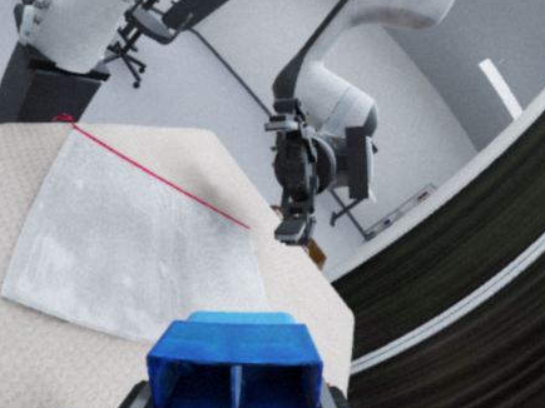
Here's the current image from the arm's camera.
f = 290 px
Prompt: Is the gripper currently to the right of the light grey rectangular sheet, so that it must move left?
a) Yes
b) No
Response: a)

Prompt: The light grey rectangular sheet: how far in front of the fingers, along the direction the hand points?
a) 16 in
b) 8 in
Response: b)

